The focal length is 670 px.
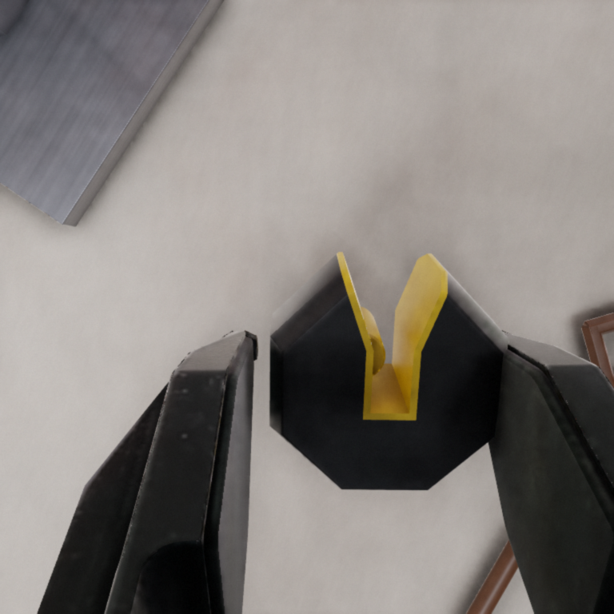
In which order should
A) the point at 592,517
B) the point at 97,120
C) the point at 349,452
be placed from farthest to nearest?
the point at 97,120
the point at 349,452
the point at 592,517

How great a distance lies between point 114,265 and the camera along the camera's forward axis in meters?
0.15

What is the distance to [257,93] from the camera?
0.474 ft

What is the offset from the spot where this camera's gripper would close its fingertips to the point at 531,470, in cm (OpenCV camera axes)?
(1.5, 1.5, -2.9)

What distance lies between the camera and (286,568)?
150 mm

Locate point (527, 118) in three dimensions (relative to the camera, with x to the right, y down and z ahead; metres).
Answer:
(0.047, -0.040, 0.145)

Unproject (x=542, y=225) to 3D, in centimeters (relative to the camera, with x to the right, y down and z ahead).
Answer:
(5.1, -1.8, 14.6)

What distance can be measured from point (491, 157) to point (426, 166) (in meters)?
0.01

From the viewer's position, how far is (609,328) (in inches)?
5.46

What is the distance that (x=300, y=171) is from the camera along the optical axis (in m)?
0.14

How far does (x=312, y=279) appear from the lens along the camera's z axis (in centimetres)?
10.0

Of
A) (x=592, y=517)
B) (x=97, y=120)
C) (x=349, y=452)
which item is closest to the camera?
(x=592, y=517)

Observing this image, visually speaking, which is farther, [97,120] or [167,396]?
[97,120]

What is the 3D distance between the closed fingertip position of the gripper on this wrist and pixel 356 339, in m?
0.02

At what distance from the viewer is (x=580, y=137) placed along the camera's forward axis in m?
0.14

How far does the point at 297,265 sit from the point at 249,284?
1.1 centimetres

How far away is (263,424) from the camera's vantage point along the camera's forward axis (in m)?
0.15

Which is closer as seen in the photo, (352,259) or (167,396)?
(167,396)

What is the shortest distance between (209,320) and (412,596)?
3.01 inches

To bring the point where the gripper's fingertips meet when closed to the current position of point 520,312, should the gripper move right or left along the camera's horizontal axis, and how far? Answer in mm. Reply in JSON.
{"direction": "right", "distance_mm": 35}

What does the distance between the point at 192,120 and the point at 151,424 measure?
0.279ft

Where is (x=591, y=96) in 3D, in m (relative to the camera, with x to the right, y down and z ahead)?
(0.061, -0.045, 0.144)

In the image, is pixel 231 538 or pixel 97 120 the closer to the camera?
pixel 231 538

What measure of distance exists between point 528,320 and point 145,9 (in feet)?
0.34

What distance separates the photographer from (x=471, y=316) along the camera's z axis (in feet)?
0.29

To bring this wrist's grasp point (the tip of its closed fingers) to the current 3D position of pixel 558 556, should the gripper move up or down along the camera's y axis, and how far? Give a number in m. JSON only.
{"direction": "down", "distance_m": 0.022}
